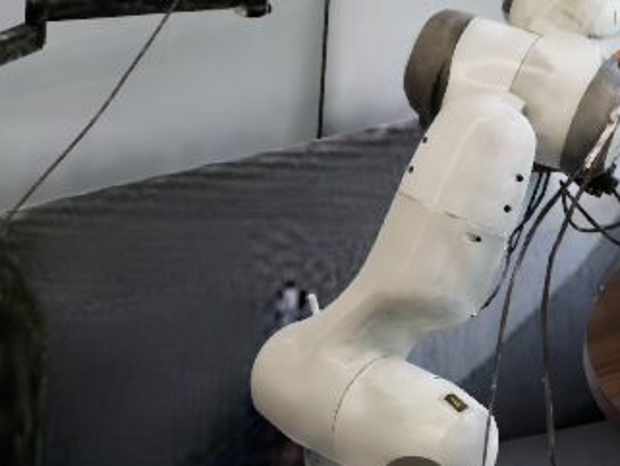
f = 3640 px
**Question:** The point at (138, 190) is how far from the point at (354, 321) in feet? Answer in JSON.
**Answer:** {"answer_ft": 4.8}

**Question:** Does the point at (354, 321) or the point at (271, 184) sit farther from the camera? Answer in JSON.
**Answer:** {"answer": "point at (271, 184)"}

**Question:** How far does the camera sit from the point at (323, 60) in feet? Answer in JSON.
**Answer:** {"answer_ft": 16.6}

